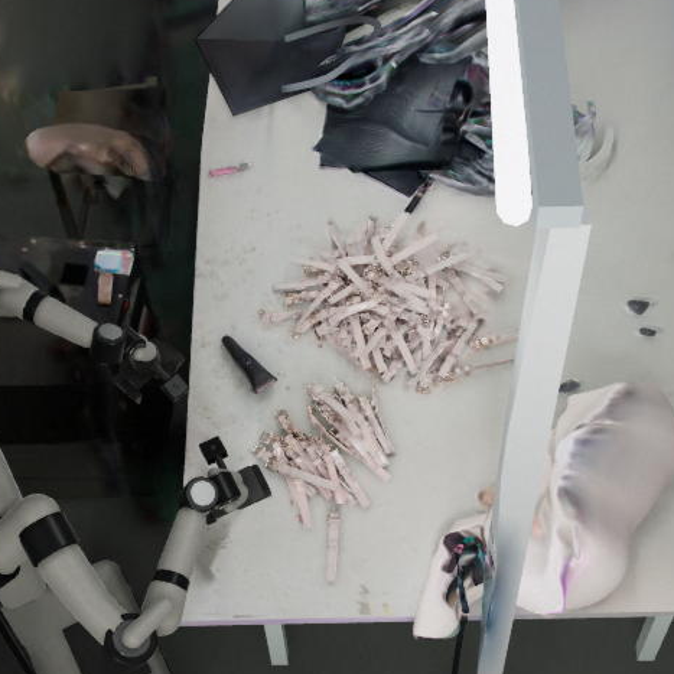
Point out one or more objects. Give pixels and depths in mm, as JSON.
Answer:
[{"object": "black flat material", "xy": [401, 156], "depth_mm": 3397}, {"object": "dark grey flat bag", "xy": [244, 68], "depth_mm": 3596}]

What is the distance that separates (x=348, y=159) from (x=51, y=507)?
4.473 feet

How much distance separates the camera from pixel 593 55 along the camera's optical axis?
3.591 metres

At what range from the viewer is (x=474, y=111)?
11.021 feet

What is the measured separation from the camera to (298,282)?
3238mm

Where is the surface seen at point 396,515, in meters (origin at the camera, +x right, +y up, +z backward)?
(0.122, -0.367, -2.907)

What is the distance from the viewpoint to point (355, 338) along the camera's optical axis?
10.131ft

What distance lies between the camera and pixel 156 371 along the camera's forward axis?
2807 mm

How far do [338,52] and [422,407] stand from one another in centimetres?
101.3

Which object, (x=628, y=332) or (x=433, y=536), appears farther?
(x=628, y=332)

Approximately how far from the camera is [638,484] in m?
2.785

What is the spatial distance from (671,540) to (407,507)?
534 millimetres

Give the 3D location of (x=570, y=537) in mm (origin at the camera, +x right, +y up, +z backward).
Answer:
(435, -374, -2643)

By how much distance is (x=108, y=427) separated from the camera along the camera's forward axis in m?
3.503

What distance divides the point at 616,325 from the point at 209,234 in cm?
95.6

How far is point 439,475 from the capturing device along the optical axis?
2.956 m

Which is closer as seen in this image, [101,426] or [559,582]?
[559,582]

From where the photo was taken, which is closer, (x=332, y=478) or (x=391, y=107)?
(x=332, y=478)
